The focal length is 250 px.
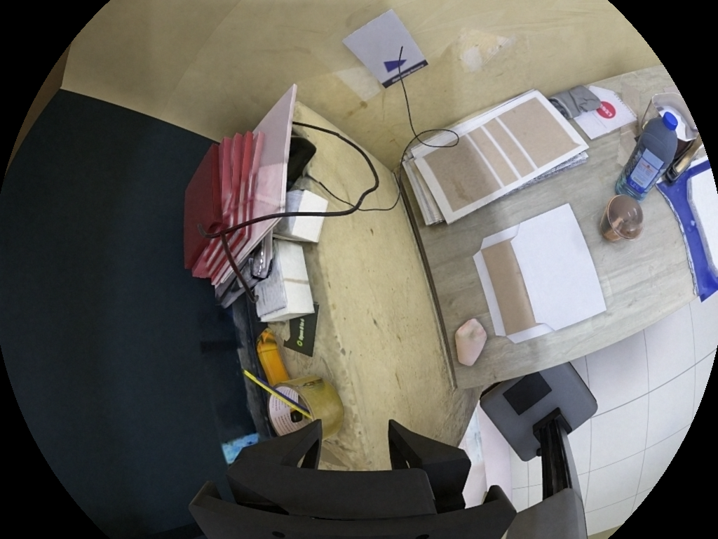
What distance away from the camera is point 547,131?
0.419 meters

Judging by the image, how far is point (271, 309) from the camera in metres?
0.292

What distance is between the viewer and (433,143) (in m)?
0.590

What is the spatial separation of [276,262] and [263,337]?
4.61 inches

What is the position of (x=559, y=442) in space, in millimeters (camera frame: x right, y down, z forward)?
(717, 619, 548)

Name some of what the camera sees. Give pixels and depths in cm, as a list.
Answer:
- flat rectangular panel [509,146]: 47.5 cm
- clear domed cup lid [626,228]: 26.5 cm
- orange elongated bar [271,362]: 32.0 cm
- black cable [346,213]: 24.4 cm

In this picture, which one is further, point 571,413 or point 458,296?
point 571,413

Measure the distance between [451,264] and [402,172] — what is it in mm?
307

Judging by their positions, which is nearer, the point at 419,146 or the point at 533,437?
the point at 419,146

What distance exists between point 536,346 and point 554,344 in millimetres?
47

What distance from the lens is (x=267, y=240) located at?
29.0cm

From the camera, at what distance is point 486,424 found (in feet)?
3.705

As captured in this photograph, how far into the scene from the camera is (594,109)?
1.193 feet

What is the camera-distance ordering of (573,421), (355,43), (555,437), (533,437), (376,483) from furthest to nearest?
(533,437)
(573,421)
(555,437)
(355,43)
(376,483)

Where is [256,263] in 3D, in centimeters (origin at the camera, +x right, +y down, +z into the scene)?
(-12.2, -0.7, 28.5)

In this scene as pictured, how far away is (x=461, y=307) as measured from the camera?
568mm

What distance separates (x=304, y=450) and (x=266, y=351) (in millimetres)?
251

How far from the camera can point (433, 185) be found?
57.9 centimetres
